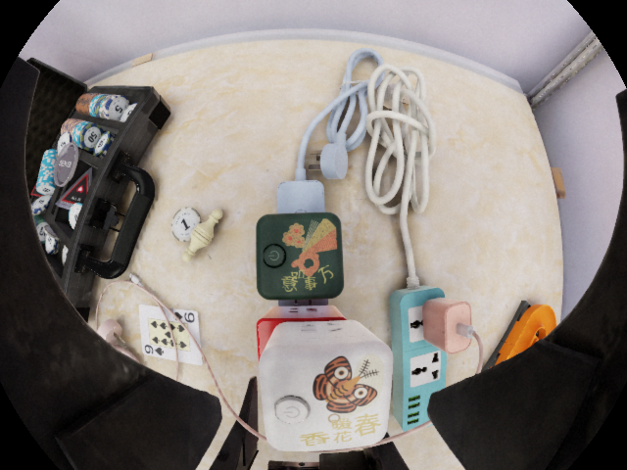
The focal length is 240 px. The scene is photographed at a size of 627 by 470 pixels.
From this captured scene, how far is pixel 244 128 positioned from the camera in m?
0.261

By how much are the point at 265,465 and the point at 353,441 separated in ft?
0.794

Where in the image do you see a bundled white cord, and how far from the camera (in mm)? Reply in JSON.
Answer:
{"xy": [390, 93], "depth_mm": 228}

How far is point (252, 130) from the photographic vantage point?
26.0 cm

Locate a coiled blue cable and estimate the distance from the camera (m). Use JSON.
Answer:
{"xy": [333, 161], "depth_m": 0.215}

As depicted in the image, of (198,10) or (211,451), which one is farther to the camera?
(198,10)

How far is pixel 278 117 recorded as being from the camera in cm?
26.3

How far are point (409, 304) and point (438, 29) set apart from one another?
0.428 meters

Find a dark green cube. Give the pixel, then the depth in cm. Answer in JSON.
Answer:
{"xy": [305, 260], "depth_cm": 15.0}

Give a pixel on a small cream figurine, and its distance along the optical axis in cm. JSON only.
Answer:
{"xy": [204, 238], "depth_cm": 22.0}

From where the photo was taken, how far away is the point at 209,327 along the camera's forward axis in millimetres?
225

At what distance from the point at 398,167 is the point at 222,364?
0.272m

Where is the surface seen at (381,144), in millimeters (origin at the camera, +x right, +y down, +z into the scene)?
(78, -104, 252)

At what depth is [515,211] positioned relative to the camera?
0.247 metres

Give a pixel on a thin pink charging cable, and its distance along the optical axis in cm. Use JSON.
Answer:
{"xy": [137, 280], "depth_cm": 22.5}

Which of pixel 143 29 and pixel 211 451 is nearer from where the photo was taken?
pixel 211 451

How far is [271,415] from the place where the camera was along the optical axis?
0.261ft

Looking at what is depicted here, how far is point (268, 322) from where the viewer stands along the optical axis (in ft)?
0.468

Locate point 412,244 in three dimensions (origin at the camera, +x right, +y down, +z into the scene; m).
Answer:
(0.106, 0.010, 0.240)

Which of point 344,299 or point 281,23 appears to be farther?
point 281,23

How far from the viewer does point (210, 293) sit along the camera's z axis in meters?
0.231

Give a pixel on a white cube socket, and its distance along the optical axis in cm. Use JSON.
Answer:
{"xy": [326, 405], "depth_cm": 8.1}
